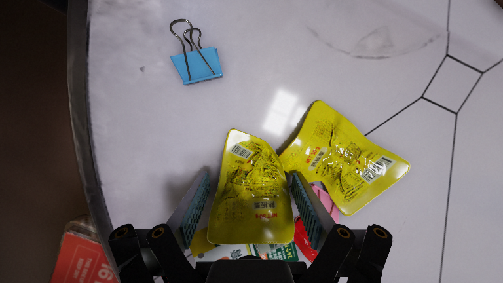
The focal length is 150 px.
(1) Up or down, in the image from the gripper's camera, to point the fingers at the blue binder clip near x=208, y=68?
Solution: up
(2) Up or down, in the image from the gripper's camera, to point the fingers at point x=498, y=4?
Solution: up
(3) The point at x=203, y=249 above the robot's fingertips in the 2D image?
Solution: no
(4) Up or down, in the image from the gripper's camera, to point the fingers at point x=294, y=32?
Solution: up
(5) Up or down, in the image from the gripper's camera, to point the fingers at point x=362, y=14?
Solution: up
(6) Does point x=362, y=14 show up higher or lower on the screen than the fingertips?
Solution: higher
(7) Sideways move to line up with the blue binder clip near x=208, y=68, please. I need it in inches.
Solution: left: 1.6
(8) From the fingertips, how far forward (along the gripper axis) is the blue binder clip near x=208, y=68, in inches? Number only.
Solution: 0.8
